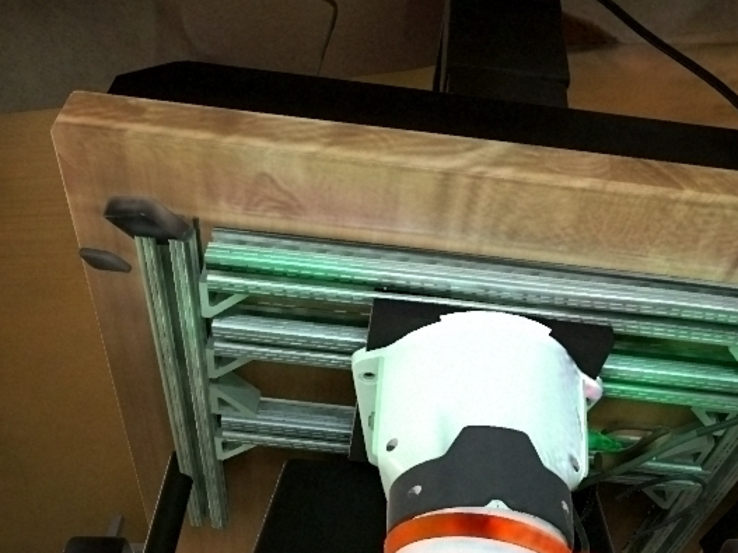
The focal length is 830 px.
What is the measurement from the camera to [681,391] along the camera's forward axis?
63.5cm

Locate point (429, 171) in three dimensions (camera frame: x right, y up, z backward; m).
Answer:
(0.039, 0.067, -0.532)

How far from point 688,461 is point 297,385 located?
0.344 metres

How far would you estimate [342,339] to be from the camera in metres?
0.618

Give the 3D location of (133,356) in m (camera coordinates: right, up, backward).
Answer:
(-0.197, -0.067, -0.701)

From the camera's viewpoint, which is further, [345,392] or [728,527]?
[728,527]

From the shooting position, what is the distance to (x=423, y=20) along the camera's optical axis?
4.102ft

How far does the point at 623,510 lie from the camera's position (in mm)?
822

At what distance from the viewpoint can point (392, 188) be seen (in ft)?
1.786

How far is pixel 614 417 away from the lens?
0.709m

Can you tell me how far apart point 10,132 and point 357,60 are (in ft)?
2.134

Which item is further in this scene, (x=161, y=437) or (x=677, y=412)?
(x=161, y=437)

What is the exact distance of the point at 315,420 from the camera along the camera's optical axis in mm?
715

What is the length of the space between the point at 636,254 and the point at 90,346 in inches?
64.09

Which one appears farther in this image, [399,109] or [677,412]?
[677,412]

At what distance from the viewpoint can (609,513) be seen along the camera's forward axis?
828 millimetres

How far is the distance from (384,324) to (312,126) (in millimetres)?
143
